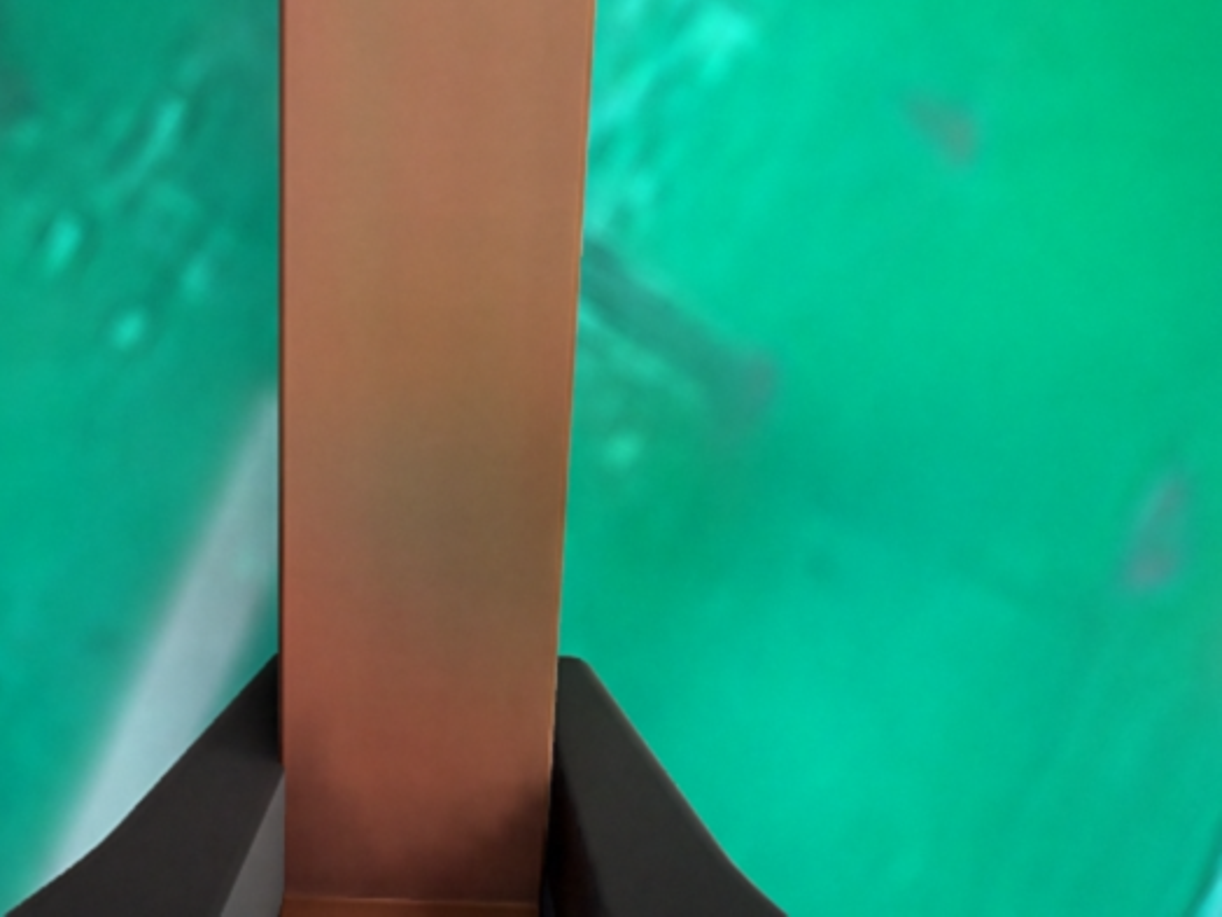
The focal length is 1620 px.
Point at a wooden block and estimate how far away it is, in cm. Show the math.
Location: (425, 8)
Opposite edges: (278, 357), (576, 357)
Apparent span = 576 − 278 = 298 px
Real span ≈ 1.5 cm
Depth = focal length × real span ÷ apparent span = 1620 × 1.5 ÷ 298 = 8.2 cm
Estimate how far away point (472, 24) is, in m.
0.078
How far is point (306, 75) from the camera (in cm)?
7.8
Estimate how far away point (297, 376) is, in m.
0.083
